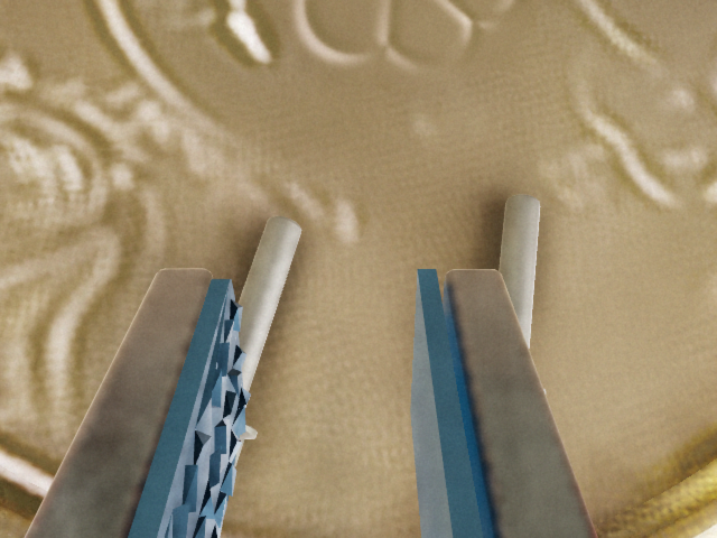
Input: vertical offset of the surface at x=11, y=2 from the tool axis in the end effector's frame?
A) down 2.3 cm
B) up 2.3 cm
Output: B
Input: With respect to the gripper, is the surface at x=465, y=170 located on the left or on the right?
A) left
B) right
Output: B
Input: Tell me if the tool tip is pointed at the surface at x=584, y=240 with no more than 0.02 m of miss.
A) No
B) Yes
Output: A
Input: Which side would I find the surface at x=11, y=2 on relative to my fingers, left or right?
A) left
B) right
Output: A
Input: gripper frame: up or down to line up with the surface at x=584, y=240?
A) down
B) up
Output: A
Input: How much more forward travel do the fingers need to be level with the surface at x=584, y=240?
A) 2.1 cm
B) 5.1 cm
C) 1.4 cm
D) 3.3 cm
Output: B
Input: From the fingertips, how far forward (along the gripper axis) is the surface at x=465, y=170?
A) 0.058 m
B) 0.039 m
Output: A
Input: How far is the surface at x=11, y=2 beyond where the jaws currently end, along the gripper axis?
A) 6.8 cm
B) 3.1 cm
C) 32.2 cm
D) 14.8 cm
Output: A
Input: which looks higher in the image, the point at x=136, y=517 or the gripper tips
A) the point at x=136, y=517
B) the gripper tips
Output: B
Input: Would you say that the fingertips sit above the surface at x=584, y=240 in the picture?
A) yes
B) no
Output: B
